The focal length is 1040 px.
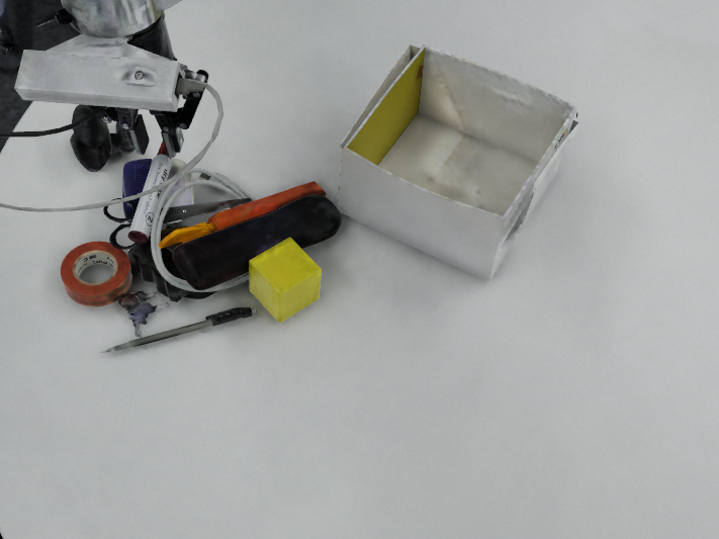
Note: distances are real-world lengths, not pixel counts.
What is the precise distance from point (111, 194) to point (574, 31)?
1.989ft

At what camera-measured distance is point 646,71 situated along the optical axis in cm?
125.8

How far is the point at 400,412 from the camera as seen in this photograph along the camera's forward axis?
949 millimetres

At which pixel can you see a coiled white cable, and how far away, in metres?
(206, 176), 1.091 metres

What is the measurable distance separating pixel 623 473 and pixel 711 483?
0.079 metres

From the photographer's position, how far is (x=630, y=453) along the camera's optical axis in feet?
3.086

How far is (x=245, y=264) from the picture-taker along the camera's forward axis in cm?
98.3

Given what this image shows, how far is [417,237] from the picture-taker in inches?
41.31

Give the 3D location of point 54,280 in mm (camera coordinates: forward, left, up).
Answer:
(1008, 297, -11)

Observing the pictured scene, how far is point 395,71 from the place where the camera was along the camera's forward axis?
3.613 feet

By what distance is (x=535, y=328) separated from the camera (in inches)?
40.03

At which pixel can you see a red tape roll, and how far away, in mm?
[105, 251], 1010 mm

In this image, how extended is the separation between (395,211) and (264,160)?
0.177 metres

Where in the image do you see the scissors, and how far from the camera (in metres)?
(176, 212), 1.027 metres

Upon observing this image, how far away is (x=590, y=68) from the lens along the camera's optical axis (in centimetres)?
125.3

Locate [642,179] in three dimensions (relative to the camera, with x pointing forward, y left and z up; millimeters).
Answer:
(1148, -312, 99)

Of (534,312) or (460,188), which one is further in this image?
(460,188)

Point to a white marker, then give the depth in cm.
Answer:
(136, 236), 98.6 cm

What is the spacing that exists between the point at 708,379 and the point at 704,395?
0.064ft

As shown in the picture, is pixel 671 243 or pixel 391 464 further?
pixel 671 243

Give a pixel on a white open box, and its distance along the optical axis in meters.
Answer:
(474,173), 1.132 meters

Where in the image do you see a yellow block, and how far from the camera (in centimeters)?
(275, 269), 97.5 centimeters

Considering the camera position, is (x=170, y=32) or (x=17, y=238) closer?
(x=17, y=238)
